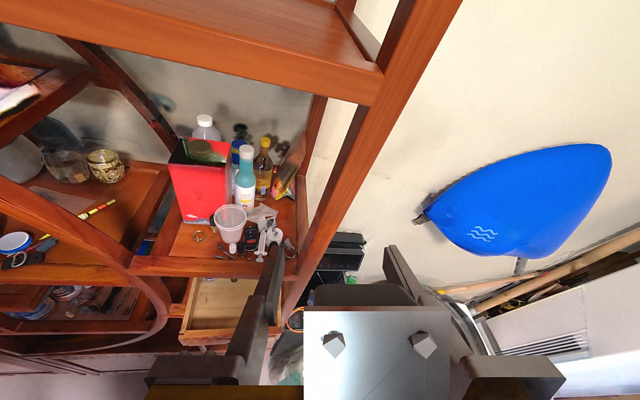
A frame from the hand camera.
> What's the distance to point 553,224 from the camera position?
(A) 252.6 cm (B) 83.8 cm (C) 145.5 cm
(B) 83.8 cm
> Estimate, in the real 3D scene, the distance from the tall red box at pixel 208,187 to the crumpled clear wrapper at pixel 253,216.
(A) 7.8 cm (B) 13.4 cm
(B) 13.4 cm
> Does the tall red box at pixel 208,187 lie beyond 93 cm of the camera?
(A) Yes (B) No
(B) No
